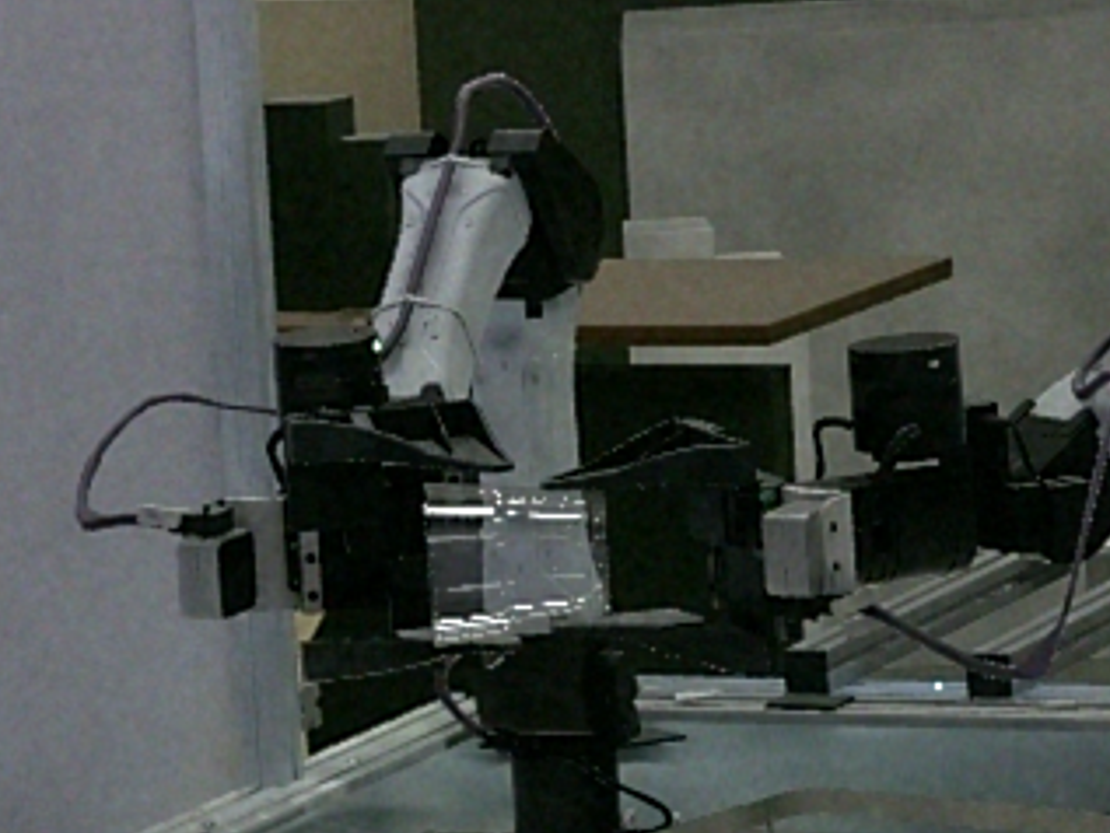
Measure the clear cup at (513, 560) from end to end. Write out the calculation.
Real size ≈ 9.0 cm
Edges: (427, 565), (605, 555)
Size in pixels = √((605 - 427)² + (565 - 555)²) = 178 px
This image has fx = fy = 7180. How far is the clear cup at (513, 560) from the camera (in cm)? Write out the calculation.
Depth = focal length · real size / size in pixels = 7180 · 9.0 / 178 = 363.0 cm
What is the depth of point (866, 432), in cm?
362.4
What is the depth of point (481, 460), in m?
3.65
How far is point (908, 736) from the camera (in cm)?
456.7
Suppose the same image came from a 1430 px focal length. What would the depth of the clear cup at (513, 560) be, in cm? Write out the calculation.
Depth = focal length · real size / size in pixels = 1430 · 9.0 / 178 = 72.3 cm
